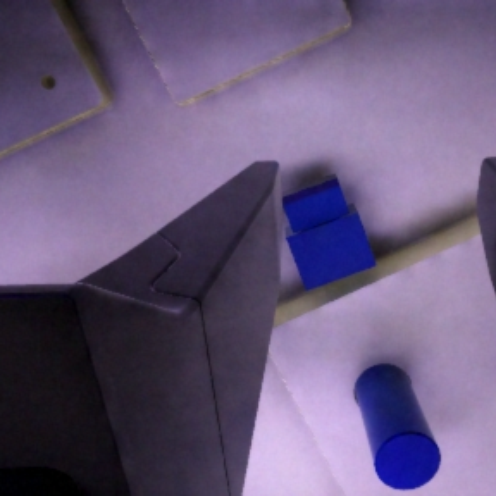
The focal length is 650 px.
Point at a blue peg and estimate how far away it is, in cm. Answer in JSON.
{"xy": [403, 434], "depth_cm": 15.1}
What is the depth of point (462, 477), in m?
0.198
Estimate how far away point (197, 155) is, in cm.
17.8
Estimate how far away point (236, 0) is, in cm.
16.0
